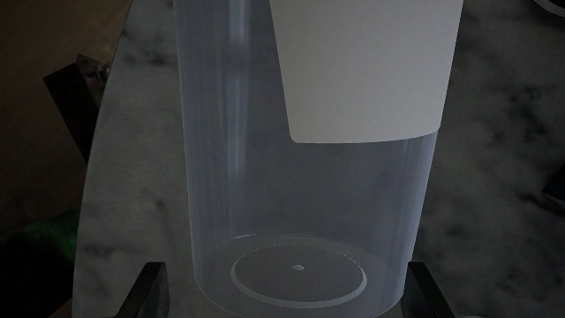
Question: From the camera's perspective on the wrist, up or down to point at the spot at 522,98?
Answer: up

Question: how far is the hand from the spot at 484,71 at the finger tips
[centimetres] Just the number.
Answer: 13.6

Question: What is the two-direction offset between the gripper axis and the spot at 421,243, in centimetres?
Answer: 7.0 to the right / 1.7 down

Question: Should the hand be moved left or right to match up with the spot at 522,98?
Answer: right

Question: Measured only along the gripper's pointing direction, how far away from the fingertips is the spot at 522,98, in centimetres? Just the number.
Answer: 6.4

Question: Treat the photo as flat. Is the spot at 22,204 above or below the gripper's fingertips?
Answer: above

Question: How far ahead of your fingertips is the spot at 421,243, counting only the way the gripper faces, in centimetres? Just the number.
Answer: 4.7

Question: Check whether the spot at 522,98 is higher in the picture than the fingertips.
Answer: yes

